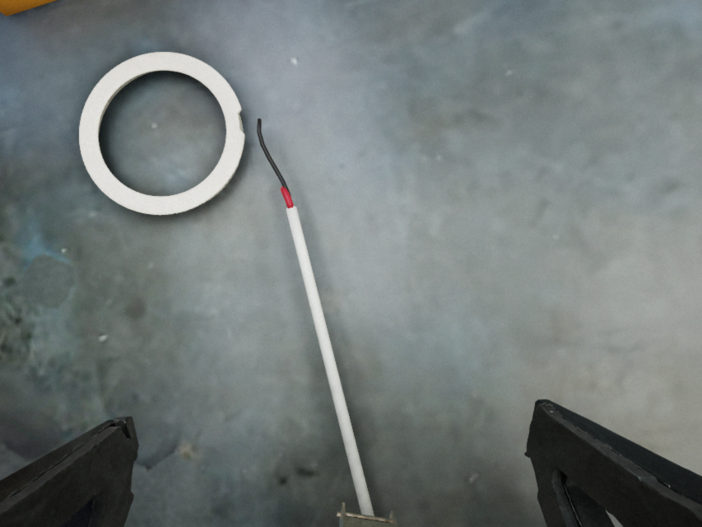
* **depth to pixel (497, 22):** 21.6 centimeters
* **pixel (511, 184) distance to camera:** 21.2 centimeters
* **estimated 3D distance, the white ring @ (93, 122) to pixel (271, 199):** 9.8 centimeters
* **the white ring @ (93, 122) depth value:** 20.1 centimeters
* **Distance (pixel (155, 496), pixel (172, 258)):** 12.4 centimeters
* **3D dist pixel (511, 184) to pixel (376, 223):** 7.6 centimeters
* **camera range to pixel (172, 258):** 20.9 centimeters
